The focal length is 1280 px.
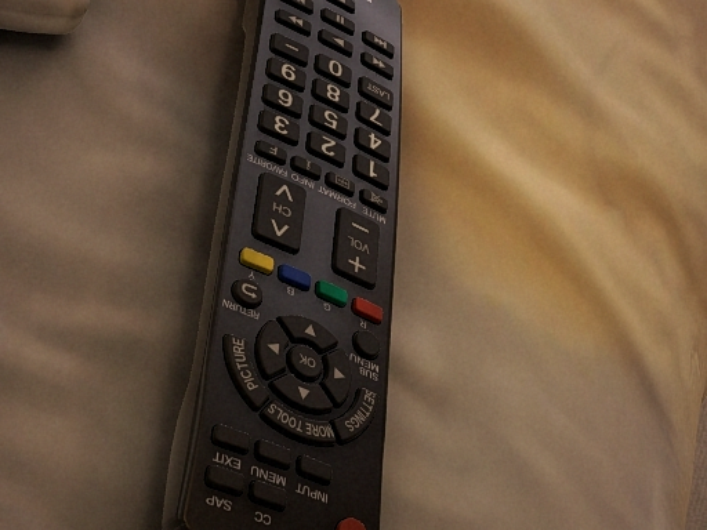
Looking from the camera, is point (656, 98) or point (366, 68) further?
point (656, 98)

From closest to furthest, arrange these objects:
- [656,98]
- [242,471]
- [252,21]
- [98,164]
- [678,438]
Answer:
[242,471] → [98,164] → [252,21] → [678,438] → [656,98]

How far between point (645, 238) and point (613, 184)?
0.023m

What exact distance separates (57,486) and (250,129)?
0.348ft

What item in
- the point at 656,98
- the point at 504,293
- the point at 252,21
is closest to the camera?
the point at 252,21

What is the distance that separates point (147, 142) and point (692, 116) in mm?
277

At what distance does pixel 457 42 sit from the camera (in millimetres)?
448

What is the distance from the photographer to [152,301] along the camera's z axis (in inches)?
12.61

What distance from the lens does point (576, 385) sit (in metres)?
0.389

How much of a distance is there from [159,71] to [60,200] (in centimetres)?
6.6

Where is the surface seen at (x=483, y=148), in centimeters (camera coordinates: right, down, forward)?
(4.4, -3.9, 43.0)

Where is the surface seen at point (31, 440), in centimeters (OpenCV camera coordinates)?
(-7.1, 3.9, 28.2)

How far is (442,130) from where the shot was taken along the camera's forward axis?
1.380 feet

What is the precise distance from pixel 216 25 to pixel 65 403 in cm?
14.4

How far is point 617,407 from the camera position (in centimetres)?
40.1

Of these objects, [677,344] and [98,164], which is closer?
[98,164]

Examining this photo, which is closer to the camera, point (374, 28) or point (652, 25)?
point (374, 28)

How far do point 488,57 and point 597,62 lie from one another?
0.217ft

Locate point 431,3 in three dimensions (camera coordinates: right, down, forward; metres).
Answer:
(0.027, -0.091, 0.446)

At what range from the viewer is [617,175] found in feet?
1.568

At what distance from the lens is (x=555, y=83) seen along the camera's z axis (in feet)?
1.575

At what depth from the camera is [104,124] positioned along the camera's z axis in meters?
0.348

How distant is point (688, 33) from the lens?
0.563m
